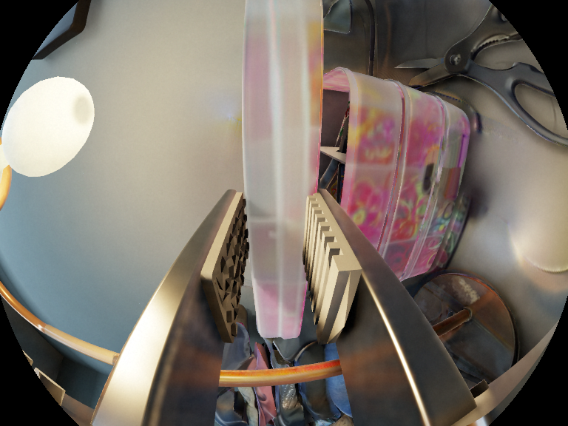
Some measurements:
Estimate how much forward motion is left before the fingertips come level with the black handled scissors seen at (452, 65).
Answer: approx. 70 mm
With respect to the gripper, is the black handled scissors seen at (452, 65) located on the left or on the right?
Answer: right
